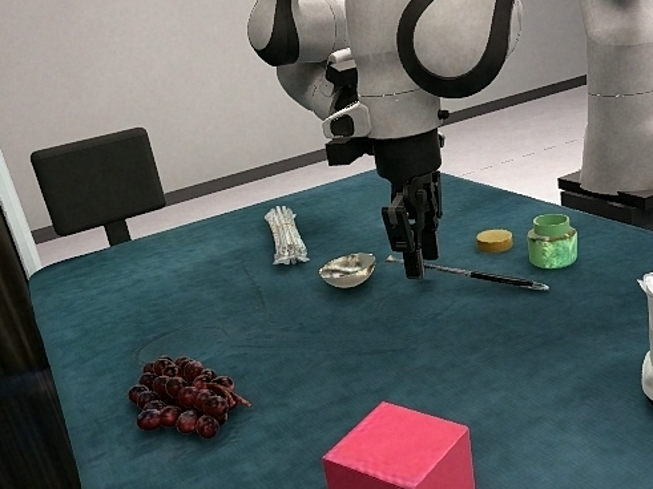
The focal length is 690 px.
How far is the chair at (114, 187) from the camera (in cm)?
151.0
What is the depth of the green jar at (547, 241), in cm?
80.5
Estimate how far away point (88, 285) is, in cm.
102.5
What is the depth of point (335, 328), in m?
0.773
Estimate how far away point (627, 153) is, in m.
0.980
